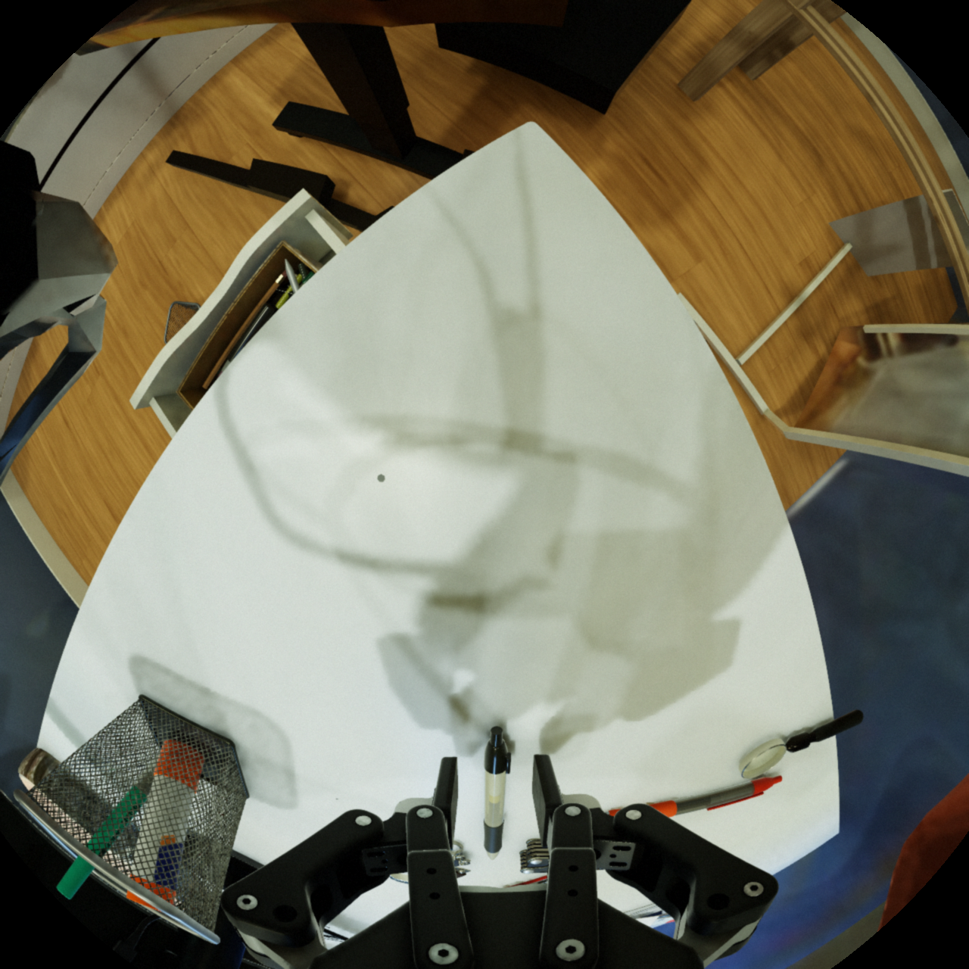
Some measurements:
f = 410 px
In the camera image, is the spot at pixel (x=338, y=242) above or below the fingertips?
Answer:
Above
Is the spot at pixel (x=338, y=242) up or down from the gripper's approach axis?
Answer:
Up
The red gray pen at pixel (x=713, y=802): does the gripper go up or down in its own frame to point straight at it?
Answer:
Down
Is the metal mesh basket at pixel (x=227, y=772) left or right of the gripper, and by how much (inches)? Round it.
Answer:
6 inches left
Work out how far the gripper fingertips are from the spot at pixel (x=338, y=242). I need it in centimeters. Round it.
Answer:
About 44 centimeters
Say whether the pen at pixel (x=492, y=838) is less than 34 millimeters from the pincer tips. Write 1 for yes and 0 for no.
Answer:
0
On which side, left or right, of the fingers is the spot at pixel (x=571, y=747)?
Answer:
Right
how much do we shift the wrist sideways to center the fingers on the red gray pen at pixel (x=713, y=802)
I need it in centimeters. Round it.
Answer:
13 centimeters right
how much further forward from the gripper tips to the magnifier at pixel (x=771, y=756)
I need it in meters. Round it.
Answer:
About 0.02 meters
